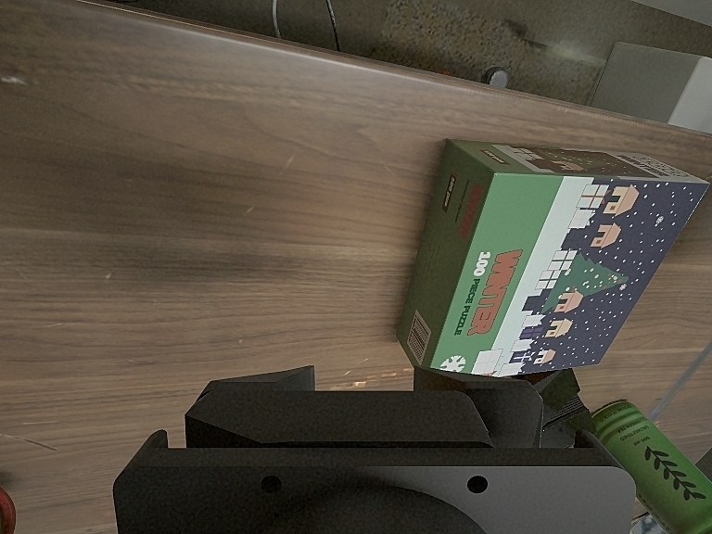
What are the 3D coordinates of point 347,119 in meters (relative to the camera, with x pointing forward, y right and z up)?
(0.238, -0.005, 0.081)

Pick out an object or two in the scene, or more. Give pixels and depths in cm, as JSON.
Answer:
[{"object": "jigsaw puzzle box", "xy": [563, 238], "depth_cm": 25.8}]

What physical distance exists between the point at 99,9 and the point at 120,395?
233mm

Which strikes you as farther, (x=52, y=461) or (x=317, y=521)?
(x=52, y=461)

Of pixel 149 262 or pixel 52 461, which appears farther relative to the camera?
pixel 52 461

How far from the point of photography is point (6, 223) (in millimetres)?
219

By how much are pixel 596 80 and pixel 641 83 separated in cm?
14.6

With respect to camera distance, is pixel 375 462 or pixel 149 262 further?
pixel 149 262

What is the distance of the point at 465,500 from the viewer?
8.5 cm

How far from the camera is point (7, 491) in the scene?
317 millimetres

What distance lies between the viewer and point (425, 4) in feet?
3.378

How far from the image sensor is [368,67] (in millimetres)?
227

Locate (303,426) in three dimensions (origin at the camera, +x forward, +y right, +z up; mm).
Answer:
(101, -12, -37)

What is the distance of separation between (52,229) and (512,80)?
1236 millimetres

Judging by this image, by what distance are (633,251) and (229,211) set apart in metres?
0.255

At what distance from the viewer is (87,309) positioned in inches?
10.09

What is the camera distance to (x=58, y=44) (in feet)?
0.609

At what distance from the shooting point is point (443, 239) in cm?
26.7
